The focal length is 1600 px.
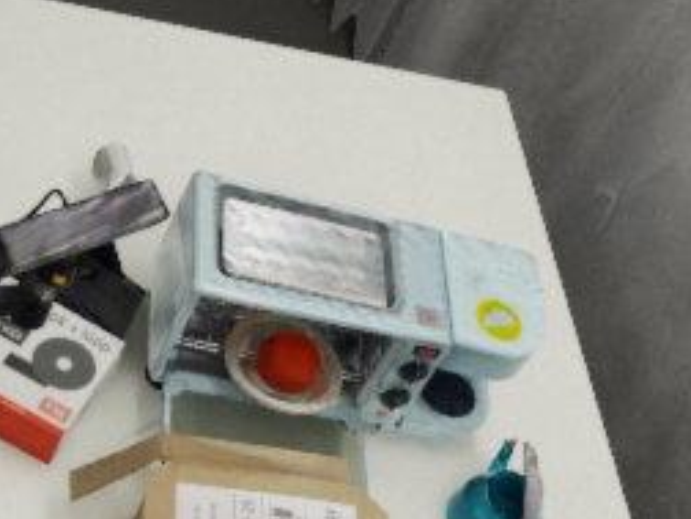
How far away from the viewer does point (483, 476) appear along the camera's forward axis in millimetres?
1940

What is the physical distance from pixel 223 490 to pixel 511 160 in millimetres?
934

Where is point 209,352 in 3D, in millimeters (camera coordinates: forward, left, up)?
(1929, 162, -112)

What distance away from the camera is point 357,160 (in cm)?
232.3

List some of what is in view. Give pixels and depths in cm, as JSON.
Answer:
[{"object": "toy tomato", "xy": [297, 352], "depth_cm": 187.8}]

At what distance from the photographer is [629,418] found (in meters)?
2.53

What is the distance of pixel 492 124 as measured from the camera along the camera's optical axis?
250.1cm

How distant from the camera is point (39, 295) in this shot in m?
1.41

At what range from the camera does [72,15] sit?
7.507 ft

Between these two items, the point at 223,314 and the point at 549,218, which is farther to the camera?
the point at 549,218

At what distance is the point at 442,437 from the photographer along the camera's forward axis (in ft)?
6.58

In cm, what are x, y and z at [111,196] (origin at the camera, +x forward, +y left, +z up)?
(136.8, 19.8, 5.3)

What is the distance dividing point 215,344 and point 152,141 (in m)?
0.41

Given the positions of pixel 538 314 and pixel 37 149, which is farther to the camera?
pixel 37 149

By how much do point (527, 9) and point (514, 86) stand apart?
0.14 m

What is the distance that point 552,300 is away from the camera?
229.0 cm

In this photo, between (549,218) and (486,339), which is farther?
(549,218)

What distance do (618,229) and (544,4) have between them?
1.609 feet
